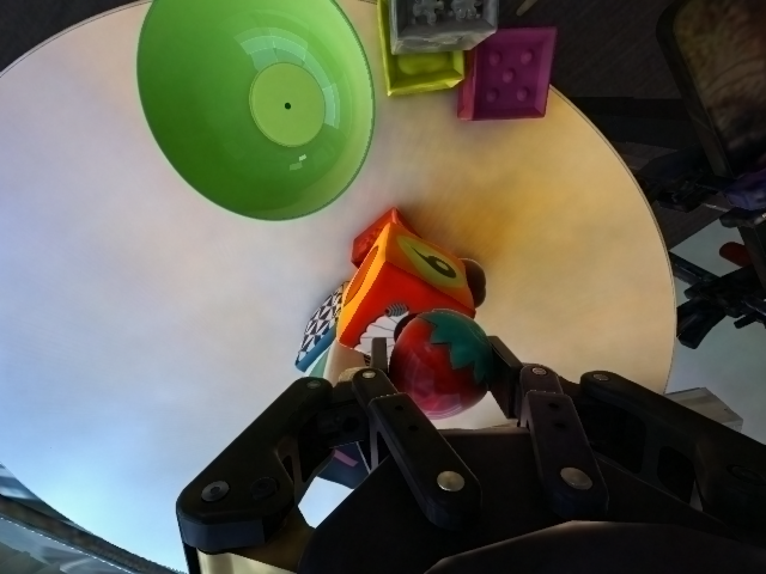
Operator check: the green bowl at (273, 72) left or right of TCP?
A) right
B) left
B)
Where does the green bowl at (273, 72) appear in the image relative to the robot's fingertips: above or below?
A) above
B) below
A)
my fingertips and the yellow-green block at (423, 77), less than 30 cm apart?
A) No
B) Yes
B)
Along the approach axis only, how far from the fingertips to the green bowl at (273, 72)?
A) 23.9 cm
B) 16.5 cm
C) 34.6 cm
B)
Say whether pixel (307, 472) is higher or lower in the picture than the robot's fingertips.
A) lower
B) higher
A)
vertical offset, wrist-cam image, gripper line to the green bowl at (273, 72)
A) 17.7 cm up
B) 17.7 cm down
A)
